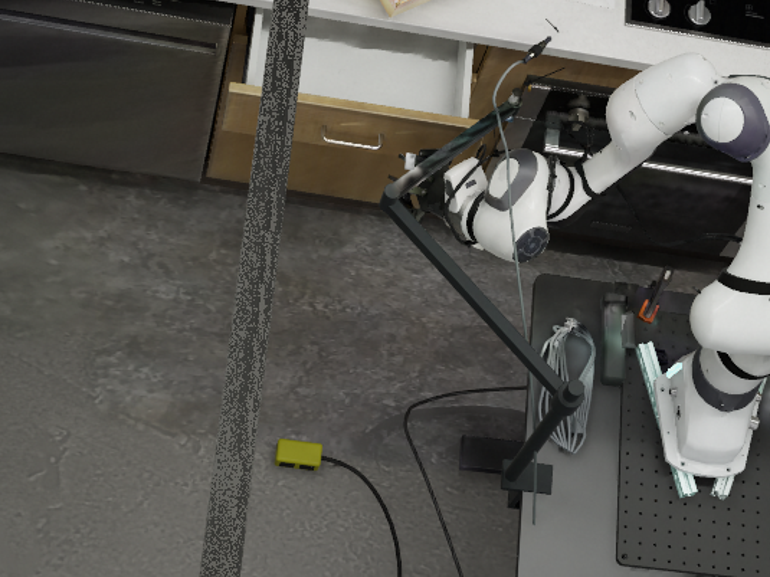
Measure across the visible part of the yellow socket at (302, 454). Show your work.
True size ≈ 9.2 cm
Endpoints: (275, 451), (320, 457)
Apparent size = √((320 − 275)² + (457 − 451)²) = 45 px
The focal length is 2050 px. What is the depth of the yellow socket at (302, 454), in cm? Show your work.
Distance from the camera = focal length × true size ÷ apparent size = 2050 × 9.2 ÷ 45 = 419.1 cm
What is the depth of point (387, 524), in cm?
410.5
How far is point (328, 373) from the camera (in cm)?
421.1
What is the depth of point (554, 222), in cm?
338.8
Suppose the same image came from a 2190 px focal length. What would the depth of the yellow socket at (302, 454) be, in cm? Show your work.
Distance from the camera = focal length × true size ÷ apparent size = 2190 × 9.2 ÷ 45 = 447.7 cm
